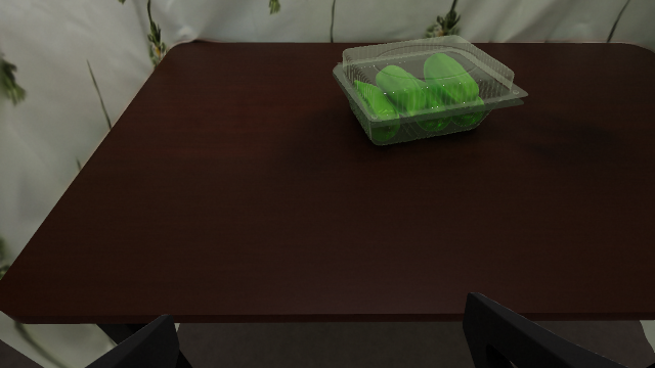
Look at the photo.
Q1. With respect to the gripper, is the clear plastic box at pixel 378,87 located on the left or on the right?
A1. right

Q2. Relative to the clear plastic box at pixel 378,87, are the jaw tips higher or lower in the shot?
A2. lower

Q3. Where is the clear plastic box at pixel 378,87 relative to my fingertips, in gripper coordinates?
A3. right: 78 millimetres; up: 20 millimetres; forward: 354 millimetres

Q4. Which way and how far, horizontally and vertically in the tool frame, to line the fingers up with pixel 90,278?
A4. left: 222 millimetres; down: 140 millimetres

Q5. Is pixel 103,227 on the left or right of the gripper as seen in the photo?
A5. left

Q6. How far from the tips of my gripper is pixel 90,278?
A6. 333 millimetres

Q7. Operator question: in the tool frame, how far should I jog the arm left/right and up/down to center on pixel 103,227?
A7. left: 235 millimetres; down: 117 millimetres

